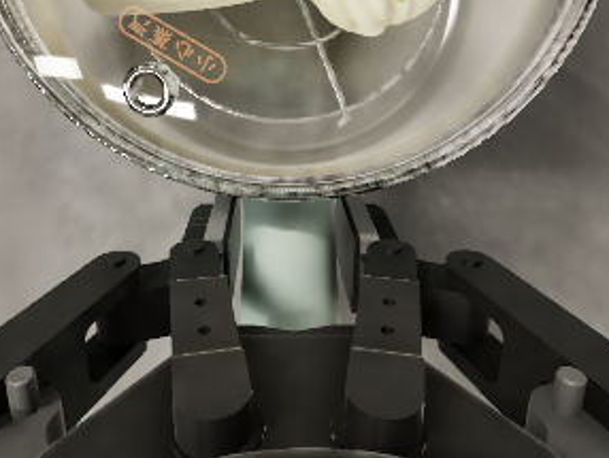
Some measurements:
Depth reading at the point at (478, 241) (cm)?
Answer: 23.6 cm
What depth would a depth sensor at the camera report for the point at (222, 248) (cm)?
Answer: 15.6 cm
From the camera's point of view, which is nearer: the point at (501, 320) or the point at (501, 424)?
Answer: The point at (501, 424)
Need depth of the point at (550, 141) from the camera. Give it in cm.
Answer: 23.3 cm
